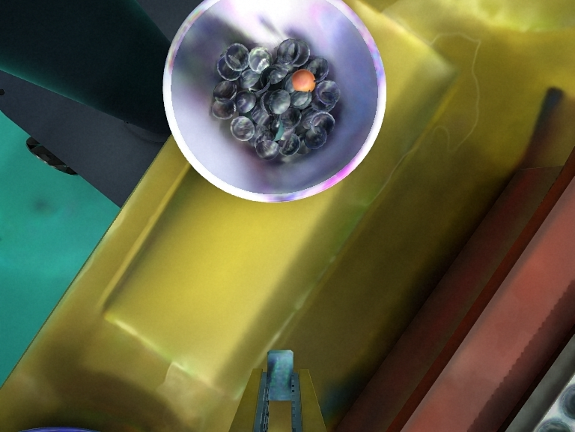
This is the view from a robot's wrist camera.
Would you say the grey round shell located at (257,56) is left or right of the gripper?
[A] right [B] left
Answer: B
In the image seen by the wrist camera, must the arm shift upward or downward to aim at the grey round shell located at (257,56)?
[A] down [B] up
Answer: B
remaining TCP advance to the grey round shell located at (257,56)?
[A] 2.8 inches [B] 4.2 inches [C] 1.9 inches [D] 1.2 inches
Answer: A
